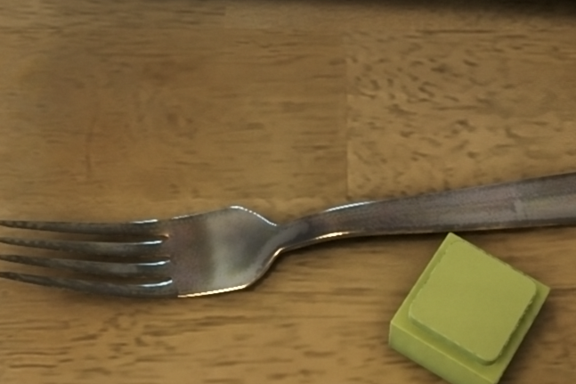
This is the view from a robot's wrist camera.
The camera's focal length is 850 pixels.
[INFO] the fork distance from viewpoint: 25.1 cm
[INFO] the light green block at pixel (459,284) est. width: 3.2 cm
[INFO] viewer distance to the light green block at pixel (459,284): 22.5 cm
